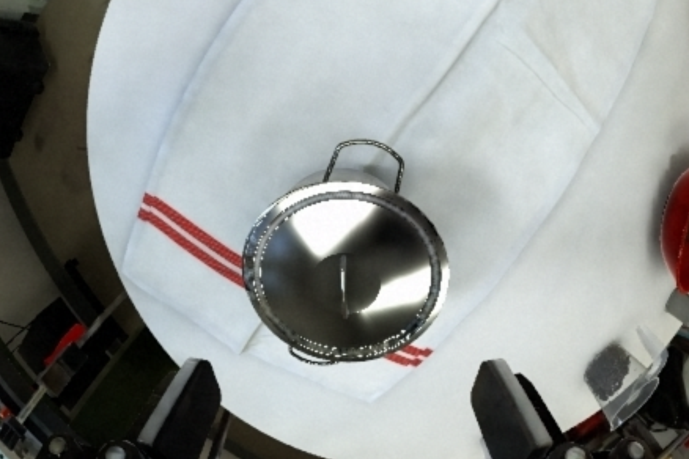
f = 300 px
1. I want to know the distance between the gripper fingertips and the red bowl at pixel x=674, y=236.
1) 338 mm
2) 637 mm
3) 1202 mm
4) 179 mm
1
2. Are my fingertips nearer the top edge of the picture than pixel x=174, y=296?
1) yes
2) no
2
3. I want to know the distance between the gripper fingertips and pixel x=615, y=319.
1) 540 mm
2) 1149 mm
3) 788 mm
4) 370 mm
4
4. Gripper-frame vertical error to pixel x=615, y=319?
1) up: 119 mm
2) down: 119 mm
2
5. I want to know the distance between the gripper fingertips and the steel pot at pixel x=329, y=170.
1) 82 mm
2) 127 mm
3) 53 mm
1
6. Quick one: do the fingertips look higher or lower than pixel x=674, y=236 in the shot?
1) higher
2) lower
2
